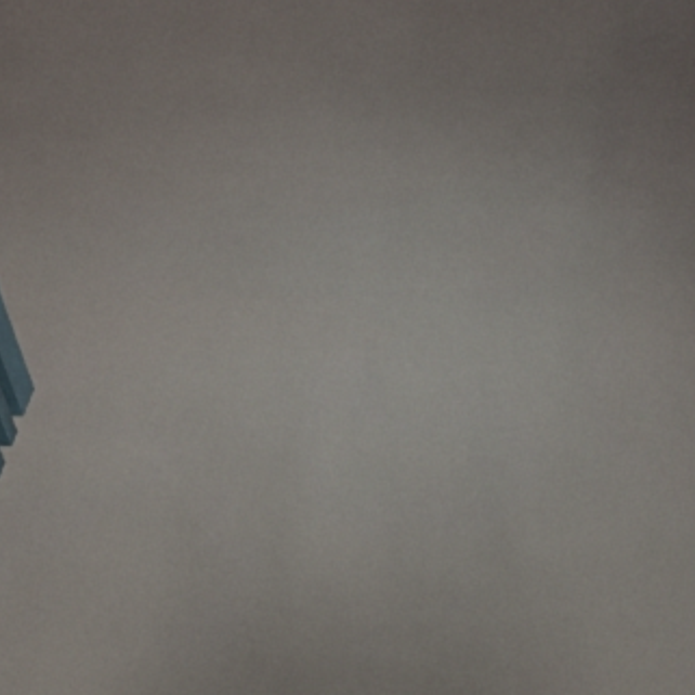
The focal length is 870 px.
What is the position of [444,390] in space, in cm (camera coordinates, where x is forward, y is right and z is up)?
(45.0, 5.0, -1.9)

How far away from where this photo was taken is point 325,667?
446 millimetres

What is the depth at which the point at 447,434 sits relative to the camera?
44.8cm

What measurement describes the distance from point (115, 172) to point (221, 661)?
0.256 metres

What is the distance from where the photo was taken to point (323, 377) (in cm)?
45.4

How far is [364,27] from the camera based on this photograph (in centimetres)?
46.4

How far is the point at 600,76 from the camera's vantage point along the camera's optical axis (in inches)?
17.84

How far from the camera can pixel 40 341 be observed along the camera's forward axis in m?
0.465

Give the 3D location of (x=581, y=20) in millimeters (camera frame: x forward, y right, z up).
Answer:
(456, 130, 182)

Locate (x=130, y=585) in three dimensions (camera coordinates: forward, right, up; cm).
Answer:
(45.5, -10.7, -11.4)

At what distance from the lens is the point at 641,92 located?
451 millimetres

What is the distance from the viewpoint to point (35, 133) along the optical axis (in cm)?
47.2

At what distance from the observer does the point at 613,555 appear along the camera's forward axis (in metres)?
0.440
